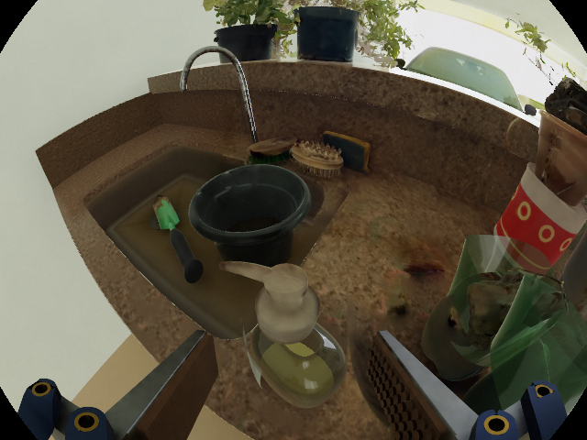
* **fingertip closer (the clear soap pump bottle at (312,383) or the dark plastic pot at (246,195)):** The clear soap pump bottle
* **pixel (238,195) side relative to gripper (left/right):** Left
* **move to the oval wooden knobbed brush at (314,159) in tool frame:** 4 cm right, then 17 cm up, then 36 cm forward
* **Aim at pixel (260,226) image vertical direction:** Up
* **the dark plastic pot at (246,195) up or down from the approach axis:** Up
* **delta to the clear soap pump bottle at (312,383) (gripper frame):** 1 cm right, then 3 cm down, then 2 cm forward
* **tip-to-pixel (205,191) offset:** 16 cm left, then 11 cm up, then 32 cm forward
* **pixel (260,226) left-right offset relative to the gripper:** 7 cm left
